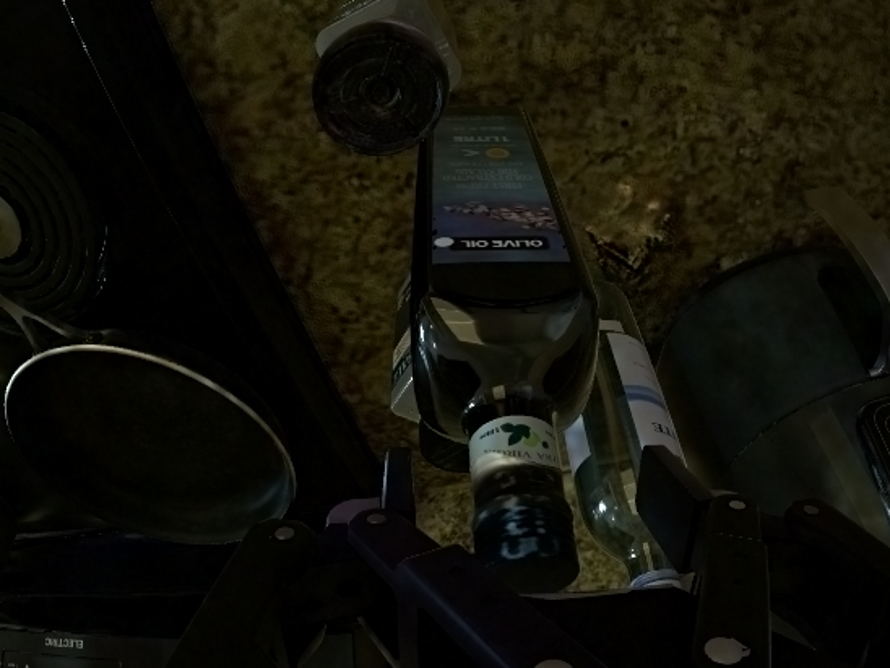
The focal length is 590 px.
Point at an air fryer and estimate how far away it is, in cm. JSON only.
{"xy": [749, 360], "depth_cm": 37.5}
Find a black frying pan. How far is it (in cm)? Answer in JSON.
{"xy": [176, 416], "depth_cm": 47.2}
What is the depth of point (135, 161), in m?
0.318
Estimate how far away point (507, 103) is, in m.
0.357
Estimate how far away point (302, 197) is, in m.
0.403
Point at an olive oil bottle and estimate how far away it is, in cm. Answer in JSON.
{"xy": [479, 228], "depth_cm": 24.4}
